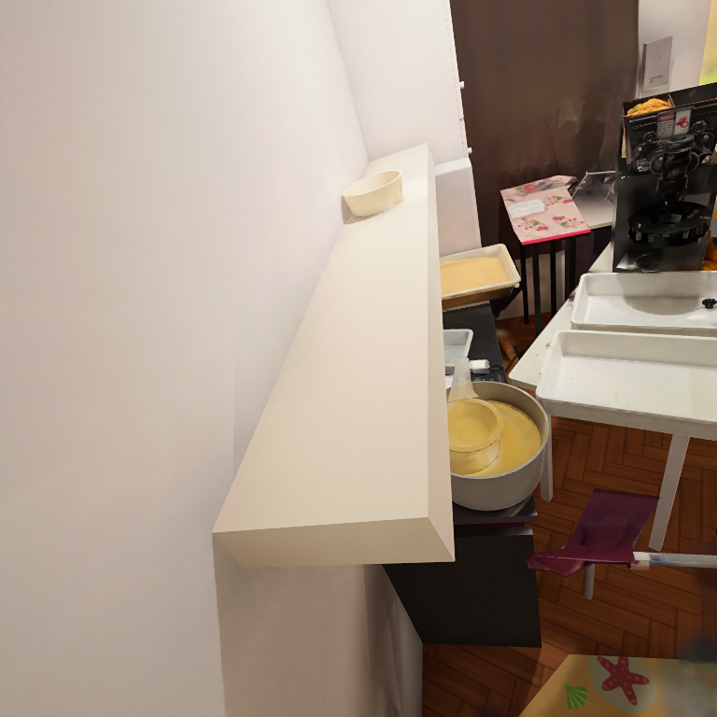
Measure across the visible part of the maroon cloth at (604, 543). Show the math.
Actual size ≈ 15.0 cm
Edges: (580, 518), (624, 564)
Size in pixels = √((624 - 580)² + (564 - 518)²) = 64 px
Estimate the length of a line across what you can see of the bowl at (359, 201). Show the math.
Actual size ≈ 17.2 cm
Edges: (348, 204), (402, 183)
Size in pixels = √((402 - 348)² + (204 - 183)²) = 58 px
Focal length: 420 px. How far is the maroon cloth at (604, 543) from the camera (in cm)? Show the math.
Depth = focal length × actual size / size in pixels = 420 × 15.0 / 64 = 98.4 cm
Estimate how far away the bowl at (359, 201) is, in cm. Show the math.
Depth = focal length × actual size / size in pixels = 420 × 17.2 / 58 = 124.6 cm
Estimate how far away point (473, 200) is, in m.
1.782
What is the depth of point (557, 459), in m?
1.862
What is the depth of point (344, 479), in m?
0.505
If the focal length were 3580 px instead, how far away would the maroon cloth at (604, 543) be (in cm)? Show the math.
Depth = focal length × actual size / size in pixels = 3580 × 15.0 / 64 = 839.1 cm
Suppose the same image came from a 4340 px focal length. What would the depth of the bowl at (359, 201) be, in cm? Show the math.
Depth = focal length × actual size / size in pixels = 4340 × 17.2 / 58 = 1287.0 cm
